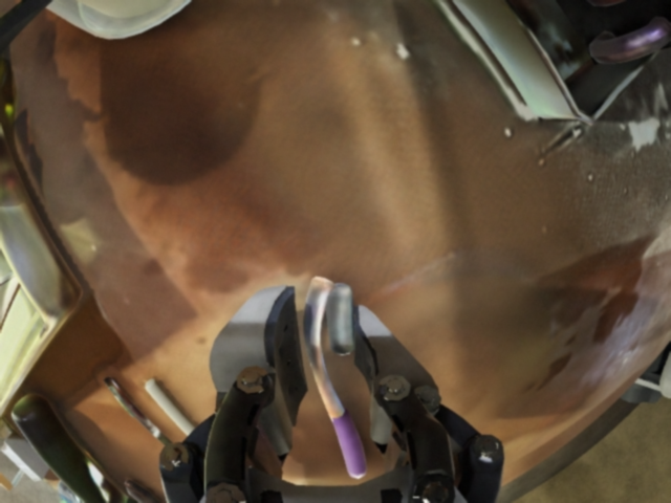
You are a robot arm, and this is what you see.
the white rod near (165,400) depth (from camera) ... 144 mm
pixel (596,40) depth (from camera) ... 62 mm
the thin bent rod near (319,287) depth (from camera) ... 119 mm
